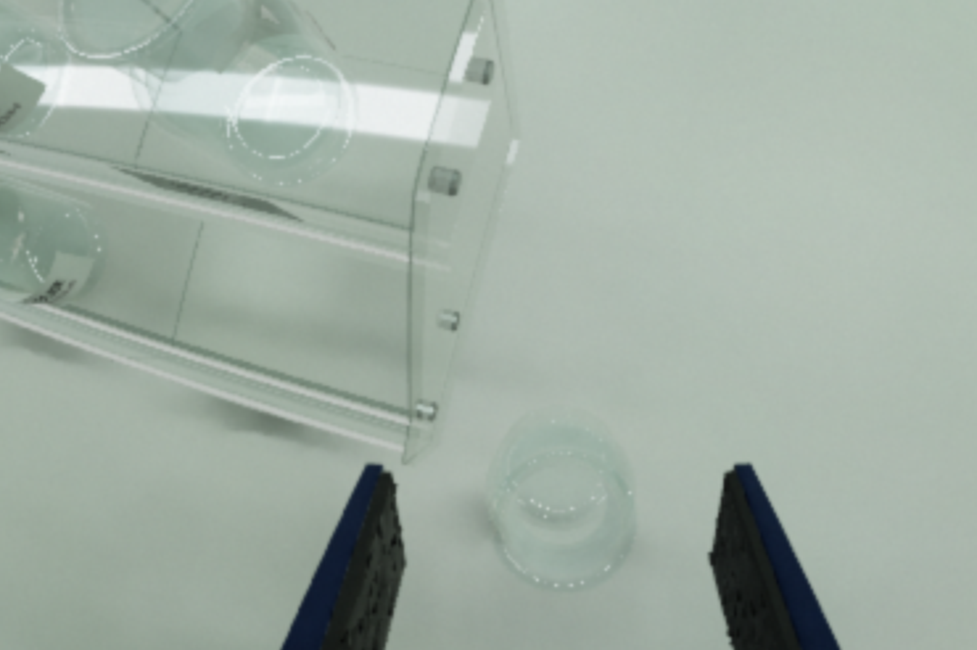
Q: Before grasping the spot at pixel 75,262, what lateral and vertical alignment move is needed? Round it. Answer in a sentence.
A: The lateral and vertical move bringing the gripper in line with the spot at pixel 75,262 is 7 inches to the left and 1 inch up.
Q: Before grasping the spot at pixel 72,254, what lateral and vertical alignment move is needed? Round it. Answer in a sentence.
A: The lateral and vertical move bringing the gripper in line with the spot at pixel 72,254 is 7 inches to the left and 1 inch up.
